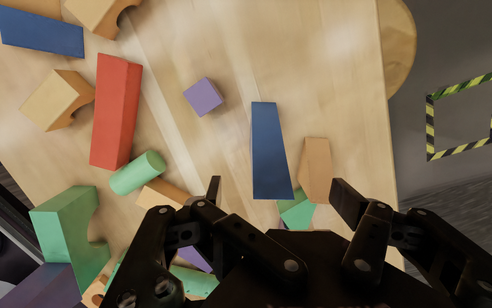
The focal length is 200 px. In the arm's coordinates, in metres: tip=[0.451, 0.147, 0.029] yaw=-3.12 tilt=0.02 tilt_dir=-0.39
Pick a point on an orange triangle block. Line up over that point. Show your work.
Orange triangle block: pixel (312, 160)
Spot straight below the gripper: (268, 164)
Error right in the image ≈ 0.077 m
Error up in the image ≈ -0.023 m
Image right, in the arm's axes = (cos(yaw), sin(yaw)) = (cos(-3.12), sin(-3.12)) = (-1.000, -0.022)
Image up, in the arm's axes = (-sin(yaw), cos(yaw)) = (0.022, -1.000)
Move = error right × image right + error up × image up = 0.077 × (-1.000, -0.022) + (-0.023) × (0.022, -1.000) = (-0.078, 0.021) m
Goal = tip + move = (0.451, 0.147) + (-0.078, 0.021) = (0.373, 0.168) m
Length of the move = √((-0.078)² + 0.021²) = 0.081 m
Lined up before the move (within 0.02 m)? 0.081 ≥ 0.02, so no
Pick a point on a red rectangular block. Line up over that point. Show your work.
Red rectangular block: pixel (117, 93)
Spot straight below the gripper: (268, 164)
Error right in the image ≈ -0.185 m
Error up in the image ≈ 0.060 m
Image right, in the arm's axes = (cos(yaw), sin(yaw)) = (cos(-3.12), sin(-3.12)) = (-1.000, -0.022)
Image up, in the arm's axes = (-sin(yaw), cos(yaw)) = (0.022, -1.000)
Move = error right × image right + error up × image up = -0.185 × (-1.000, -0.022) + 0.060 × (0.022, -1.000) = (0.186, -0.056) m
Goal = tip + move = (0.451, 0.147) + (0.186, -0.056) = (0.637, 0.091) m
Length of the move = √(0.186² + (-0.056)²) = 0.194 m
Lined up before the move (within 0.02 m)? 0.194 ≥ 0.02, so no
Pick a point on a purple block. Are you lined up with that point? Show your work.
Purple block: pixel (204, 98)
Spot straight below the gripper: (268, 164)
Error right in the image ≈ -0.077 m
Error up in the image ≈ 0.058 m
Image right, in the arm's axes = (cos(yaw), sin(yaw)) = (cos(-3.12), sin(-3.12)) = (-1.000, -0.022)
Image up, in the arm's axes = (-sin(yaw), cos(yaw)) = (0.022, -1.000)
Move = error right × image right + error up × image up = -0.077 × (-1.000, -0.022) + 0.058 × (0.022, -1.000) = (0.078, -0.056) m
Goal = tip + move = (0.451, 0.147) + (0.078, -0.056) = (0.529, 0.091) m
Length of the move = √(0.078² + (-0.056)²) = 0.096 m
Lined up (within 0.02 m)? 0.096 ≥ 0.02, so no
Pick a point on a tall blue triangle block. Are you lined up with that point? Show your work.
Tall blue triangle block: pixel (270, 138)
Spot straight below the gripper: (268, 164)
Error right in the image ≈ 0.005 m
Error up in the image ≈ 0.018 m
Image right, in the arm's axes = (cos(yaw), sin(yaw)) = (cos(-3.12), sin(-3.12)) = (-1.000, -0.022)
Image up, in the arm's axes = (-sin(yaw), cos(yaw)) = (0.022, -1.000)
Move = error right × image right + error up × image up = 0.005 × (-1.000, -0.022) + 0.018 × (0.022, -1.000) = (-0.005, -0.018) m
Goal = tip + move = (0.451, 0.147) + (-0.005, -0.018) = (0.446, 0.129) m
Length of the move = √((-0.005)² + (-0.018)²) = 0.019 m
Lined up (within 0.02 m)? 0.019 < 0.02, so yes
